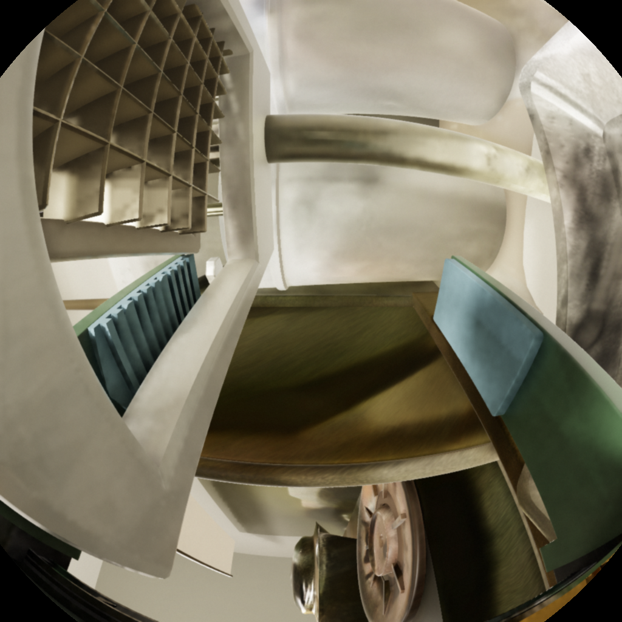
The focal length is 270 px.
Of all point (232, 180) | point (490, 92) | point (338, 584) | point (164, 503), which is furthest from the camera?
point (338, 584)

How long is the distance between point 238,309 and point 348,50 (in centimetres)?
19.4

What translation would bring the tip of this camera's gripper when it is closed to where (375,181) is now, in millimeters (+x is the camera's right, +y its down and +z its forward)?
(45, -87, 92)

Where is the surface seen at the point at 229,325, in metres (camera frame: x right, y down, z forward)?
(-0.020, 0.004, 0.065)

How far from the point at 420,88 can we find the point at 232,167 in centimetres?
18.4

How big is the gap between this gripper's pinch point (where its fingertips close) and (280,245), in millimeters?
120

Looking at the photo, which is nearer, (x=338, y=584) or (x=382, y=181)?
(x=382, y=181)

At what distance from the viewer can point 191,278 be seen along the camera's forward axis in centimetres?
7.9

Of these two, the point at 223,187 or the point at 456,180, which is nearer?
the point at 223,187

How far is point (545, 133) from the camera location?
0.077 m

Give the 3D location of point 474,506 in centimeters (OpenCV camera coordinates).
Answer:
(15.5, 18.5, 17.2)

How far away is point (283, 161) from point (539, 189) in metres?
0.152

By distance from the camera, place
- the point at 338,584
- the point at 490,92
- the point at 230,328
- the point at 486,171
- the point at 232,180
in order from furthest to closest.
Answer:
the point at 338,584 > the point at 490,92 > the point at 486,171 > the point at 232,180 > the point at 230,328

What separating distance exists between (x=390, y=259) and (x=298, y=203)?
8.7 centimetres

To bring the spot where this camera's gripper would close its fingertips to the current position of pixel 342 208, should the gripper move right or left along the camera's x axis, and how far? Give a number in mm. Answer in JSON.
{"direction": "right", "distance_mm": 20}

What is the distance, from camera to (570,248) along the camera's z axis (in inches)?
3.19

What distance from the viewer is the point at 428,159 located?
0.107 m

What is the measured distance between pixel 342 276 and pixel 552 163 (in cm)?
18.1

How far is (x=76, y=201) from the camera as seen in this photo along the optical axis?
0.025 m

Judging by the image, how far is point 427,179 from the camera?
0.177 m

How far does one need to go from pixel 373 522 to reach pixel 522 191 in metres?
0.413

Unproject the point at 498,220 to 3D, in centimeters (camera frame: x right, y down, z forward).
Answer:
(16.4, -8.0, 18.6)

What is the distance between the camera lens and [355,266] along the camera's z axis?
0.710 ft

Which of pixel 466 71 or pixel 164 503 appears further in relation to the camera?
pixel 466 71

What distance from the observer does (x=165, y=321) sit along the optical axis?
0.209 ft

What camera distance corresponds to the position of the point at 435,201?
181mm

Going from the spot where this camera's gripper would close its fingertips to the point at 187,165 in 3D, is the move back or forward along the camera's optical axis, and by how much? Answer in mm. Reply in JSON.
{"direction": "back", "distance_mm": 34}
